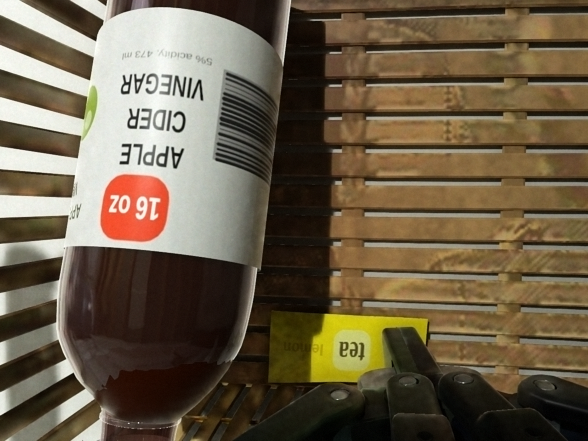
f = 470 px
Find the distance between the slatted basket at (548, 27) and the camera. Spell it out.
Answer: Eighteen centimetres.
Work out how far the dark bottle at (204, 108) is from the camera's viewpoint. Spell it out.
Answer: Thirteen centimetres.
Distance from the dark bottle at (204, 108) to the slatted basket at (548, 27)? Spell it out.
Answer: Fourteen centimetres.
